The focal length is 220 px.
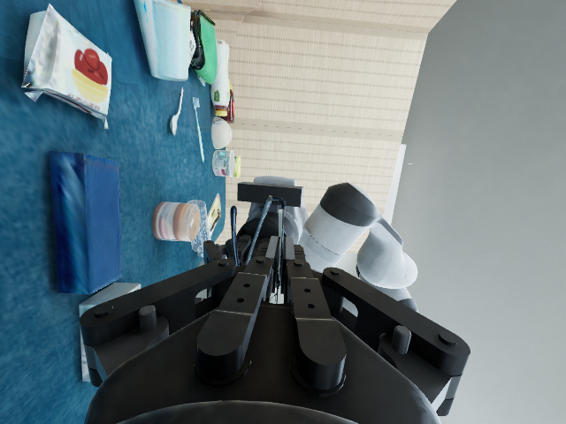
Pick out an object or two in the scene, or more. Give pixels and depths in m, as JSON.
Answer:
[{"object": "light blue mug", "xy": [152, 15], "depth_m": 0.335}, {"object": "blue box", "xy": [70, 218], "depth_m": 0.238}]

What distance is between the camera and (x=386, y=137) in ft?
4.46

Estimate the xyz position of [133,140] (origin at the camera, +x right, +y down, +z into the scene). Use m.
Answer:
(-0.245, -0.118, 0.365)

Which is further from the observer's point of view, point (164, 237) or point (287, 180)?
point (164, 237)

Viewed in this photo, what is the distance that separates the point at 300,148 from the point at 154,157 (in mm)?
1035

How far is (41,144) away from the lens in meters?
0.22

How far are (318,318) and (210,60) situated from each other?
71.2 centimetres

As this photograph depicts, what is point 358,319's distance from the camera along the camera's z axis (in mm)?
93

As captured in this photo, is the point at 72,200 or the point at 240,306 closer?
the point at 240,306

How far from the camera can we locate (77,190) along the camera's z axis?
23.5cm

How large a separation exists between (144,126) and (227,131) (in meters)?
0.46

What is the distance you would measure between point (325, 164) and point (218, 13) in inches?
37.35

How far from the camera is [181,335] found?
0.07 m

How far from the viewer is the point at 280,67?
1.20 metres

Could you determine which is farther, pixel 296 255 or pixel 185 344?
pixel 296 255

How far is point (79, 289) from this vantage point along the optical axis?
24.7 centimetres

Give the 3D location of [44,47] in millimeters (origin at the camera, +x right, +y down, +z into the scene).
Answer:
(-215, -149, 201)

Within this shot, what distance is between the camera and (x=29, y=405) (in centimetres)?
22.6
